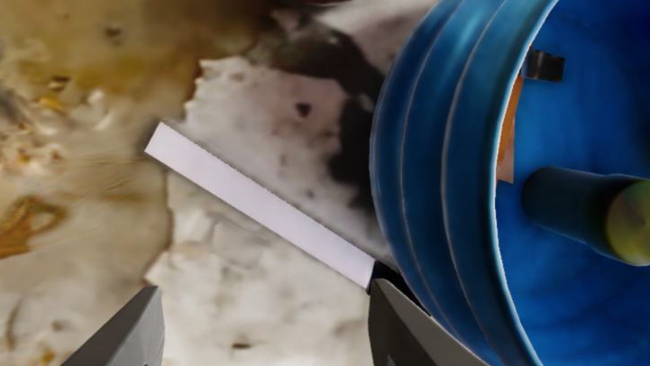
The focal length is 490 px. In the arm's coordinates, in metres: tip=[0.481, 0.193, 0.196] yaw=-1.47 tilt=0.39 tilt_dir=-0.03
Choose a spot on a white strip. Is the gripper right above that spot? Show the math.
White strip: at (339, 250)
Spot straight below the gripper: (247, 186)
Gap right in the picture ≈ 0.051 m
Gap up in the picture ≈ -0.037 m
Picture right, in the arm's axes = (cos(yaw), sin(yaw)) = (cos(-1.47), sin(-1.47)) = (0.101, -0.995)
Picture up, in the arm's axes = (-sin(yaw), cos(yaw)) = (0.995, 0.101)
Move = gap right × picture right + gap up × picture up = 0.051 × (0.101, -0.995) + (-0.037) × (0.995, 0.101) = (-0.032, -0.054) m
Goal = tip + move = (0.481, 0.193) + (-0.032, -0.054) = (0.449, 0.139) m
Distance to move = √((-0.032)² + (-0.054)²) = 0.063 m
Lined up (within 0.02 m)? 0.063 ≥ 0.02, so no
